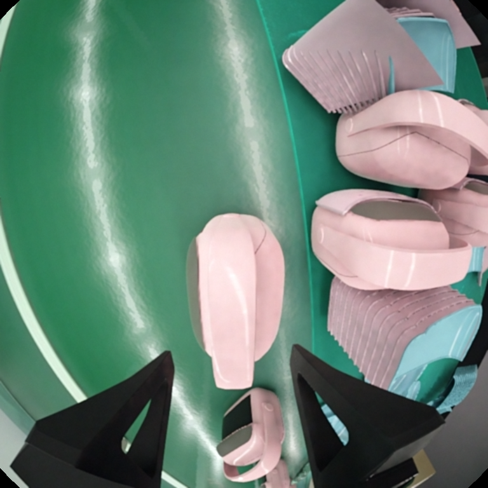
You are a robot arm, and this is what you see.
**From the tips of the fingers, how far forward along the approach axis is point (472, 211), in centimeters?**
That'd be 3.3cm.

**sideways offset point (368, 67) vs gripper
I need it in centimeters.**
8.2cm to the right, more or less.

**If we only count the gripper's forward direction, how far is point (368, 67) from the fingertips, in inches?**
It's 1.2in.

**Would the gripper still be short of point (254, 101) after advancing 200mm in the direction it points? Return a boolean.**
false

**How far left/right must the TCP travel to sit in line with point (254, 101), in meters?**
Approximately 0.023m to the right.

